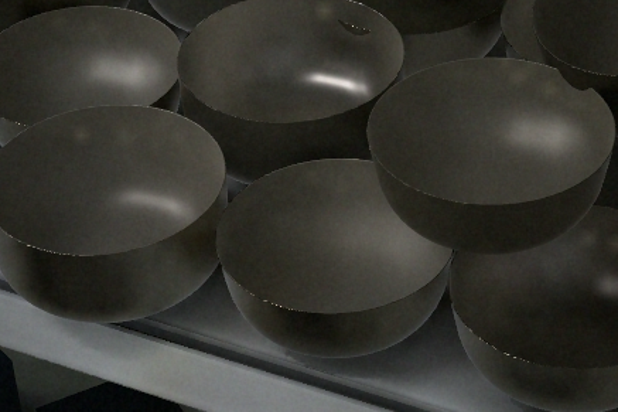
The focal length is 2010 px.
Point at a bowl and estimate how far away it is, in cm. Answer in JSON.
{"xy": [443, 176], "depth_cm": 105.4}
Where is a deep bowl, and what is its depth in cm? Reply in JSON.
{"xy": [135, 181], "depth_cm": 112.3}
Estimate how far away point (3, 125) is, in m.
1.14
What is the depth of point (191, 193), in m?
1.11
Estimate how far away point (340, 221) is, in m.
1.09
